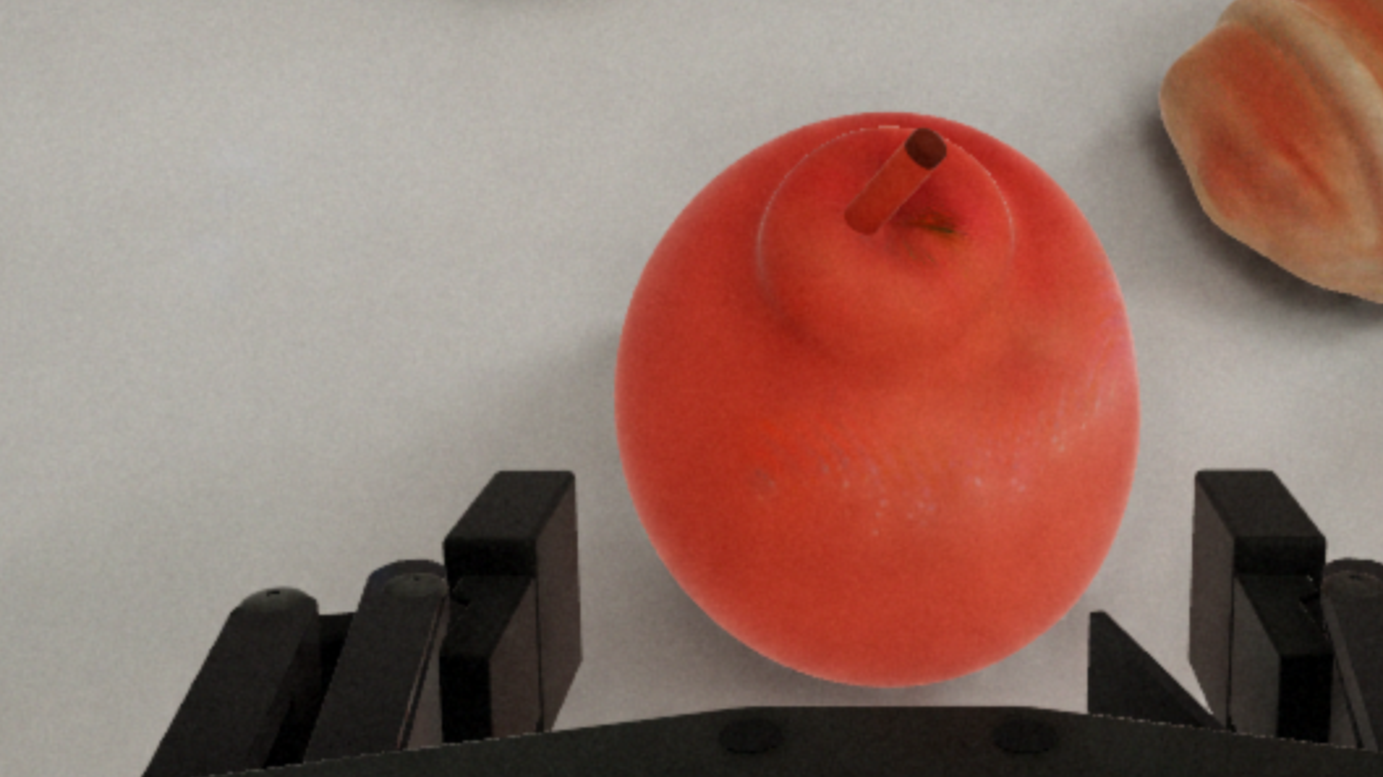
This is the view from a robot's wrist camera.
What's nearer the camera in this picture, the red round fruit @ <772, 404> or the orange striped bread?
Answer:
The red round fruit
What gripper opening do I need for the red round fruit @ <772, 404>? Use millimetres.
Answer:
Around 66 mm
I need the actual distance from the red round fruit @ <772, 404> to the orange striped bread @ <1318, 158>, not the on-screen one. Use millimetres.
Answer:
Around 107 mm
